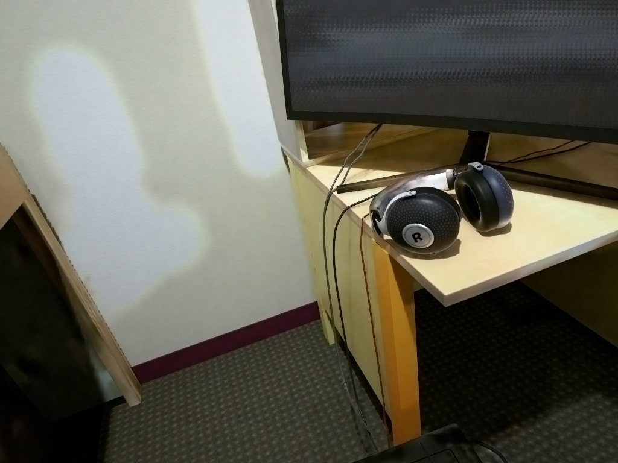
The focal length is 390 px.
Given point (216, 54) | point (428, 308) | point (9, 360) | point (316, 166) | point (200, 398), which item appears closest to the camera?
point (316, 166)

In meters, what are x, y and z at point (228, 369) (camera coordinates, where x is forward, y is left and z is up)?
(1.468, 0.301, -0.518)

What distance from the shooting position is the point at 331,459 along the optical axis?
1.113 meters

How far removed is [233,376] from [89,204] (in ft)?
2.521

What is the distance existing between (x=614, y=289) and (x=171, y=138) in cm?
136.0

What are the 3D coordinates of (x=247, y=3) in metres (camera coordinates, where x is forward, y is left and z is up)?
(1.056, 0.165, 0.615)

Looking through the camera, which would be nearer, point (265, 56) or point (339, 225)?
point (339, 225)

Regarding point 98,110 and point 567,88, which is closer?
point 567,88

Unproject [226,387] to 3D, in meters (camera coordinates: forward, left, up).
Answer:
(1.399, 0.294, -0.556)

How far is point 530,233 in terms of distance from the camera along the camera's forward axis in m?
0.591

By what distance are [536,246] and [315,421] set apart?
36.44 inches

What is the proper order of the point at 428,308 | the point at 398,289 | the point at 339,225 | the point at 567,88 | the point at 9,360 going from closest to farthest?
the point at 567,88 < the point at 398,289 < the point at 339,225 < the point at 9,360 < the point at 428,308

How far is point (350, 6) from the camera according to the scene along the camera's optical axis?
72.1 cm

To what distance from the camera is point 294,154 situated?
105.0 cm

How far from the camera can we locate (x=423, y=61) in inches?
26.74

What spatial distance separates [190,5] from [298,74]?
419 mm

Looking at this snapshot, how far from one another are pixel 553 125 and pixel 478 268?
246 mm

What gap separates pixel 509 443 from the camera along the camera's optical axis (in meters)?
1.067

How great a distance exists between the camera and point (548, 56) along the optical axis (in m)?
0.556

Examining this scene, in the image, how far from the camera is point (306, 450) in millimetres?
1150

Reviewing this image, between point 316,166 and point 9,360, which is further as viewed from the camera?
point 9,360

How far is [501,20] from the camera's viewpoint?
580 millimetres

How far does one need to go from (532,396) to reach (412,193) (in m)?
0.987
